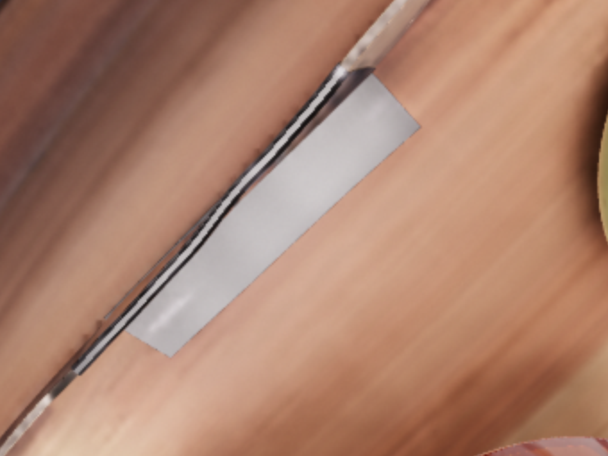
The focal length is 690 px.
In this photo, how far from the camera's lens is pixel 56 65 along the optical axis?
9.9 centimetres

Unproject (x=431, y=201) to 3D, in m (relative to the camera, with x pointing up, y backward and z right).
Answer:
(0.004, -0.101, 0.019)

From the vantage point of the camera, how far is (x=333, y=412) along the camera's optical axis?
0.357ft

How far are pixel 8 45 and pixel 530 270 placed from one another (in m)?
0.088

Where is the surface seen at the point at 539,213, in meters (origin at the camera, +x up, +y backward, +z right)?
(0.003, -0.101, 0.036)

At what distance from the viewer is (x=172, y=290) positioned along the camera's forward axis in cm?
10.5

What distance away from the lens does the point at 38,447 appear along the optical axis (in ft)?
0.370

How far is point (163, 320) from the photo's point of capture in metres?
0.107

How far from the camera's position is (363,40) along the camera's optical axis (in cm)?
7.5

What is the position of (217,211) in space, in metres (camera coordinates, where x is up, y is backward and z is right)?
(0.002, -0.079, -0.010)

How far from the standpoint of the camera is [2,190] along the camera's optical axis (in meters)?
0.104

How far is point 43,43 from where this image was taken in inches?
3.89

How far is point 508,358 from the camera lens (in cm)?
10.6

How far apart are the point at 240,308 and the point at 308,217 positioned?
1.8 cm
